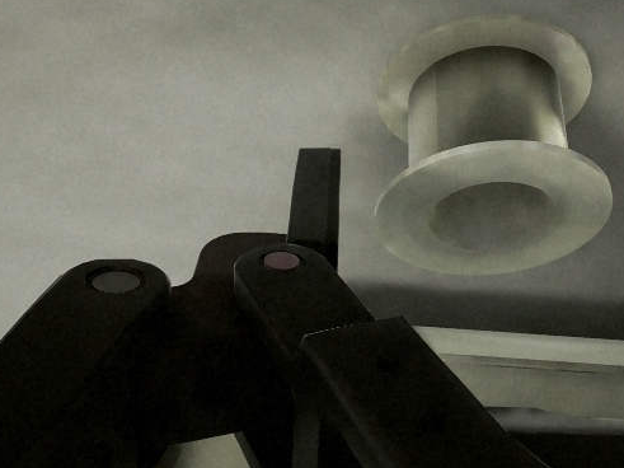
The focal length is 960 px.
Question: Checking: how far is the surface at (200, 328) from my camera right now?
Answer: The camera's distance to the surface at (200, 328) comes out to 0.113 meters.

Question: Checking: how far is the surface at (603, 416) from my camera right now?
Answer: The camera's distance to the surface at (603, 416) comes out to 0.214 meters.

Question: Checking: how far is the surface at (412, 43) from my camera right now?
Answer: The camera's distance to the surface at (412, 43) comes out to 0.183 meters.

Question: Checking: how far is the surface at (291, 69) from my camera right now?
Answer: The camera's distance to the surface at (291, 69) comes out to 0.193 meters.

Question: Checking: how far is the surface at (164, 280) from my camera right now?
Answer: The camera's distance to the surface at (164, 280) comes out to 0.113 meters.

